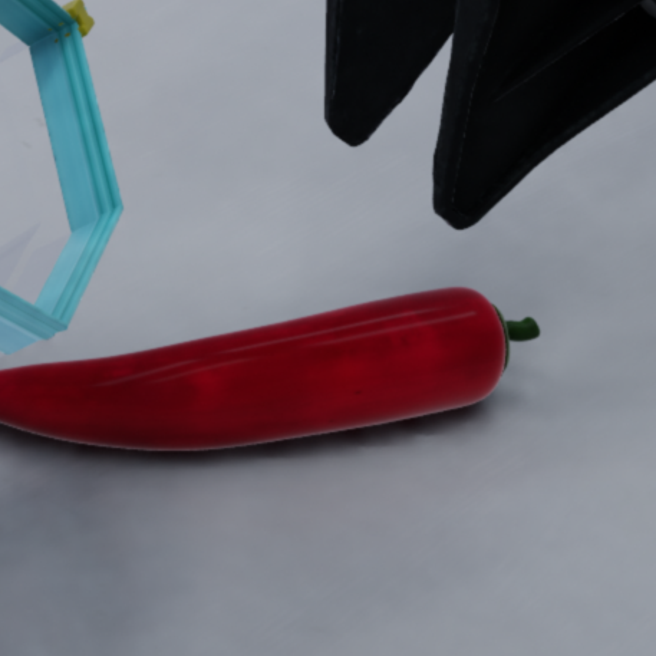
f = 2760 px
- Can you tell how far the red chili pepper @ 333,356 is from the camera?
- The red chili pepper @ 333,356 sits about 74.0 cm away.
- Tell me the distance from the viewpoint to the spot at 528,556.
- I'd say 71.6 cm.
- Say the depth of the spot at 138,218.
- It's 86.6 cm away.
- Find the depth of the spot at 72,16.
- About 65.3 cm from the camera.
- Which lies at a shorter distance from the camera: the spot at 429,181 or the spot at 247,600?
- Going with the spot at 247,600.
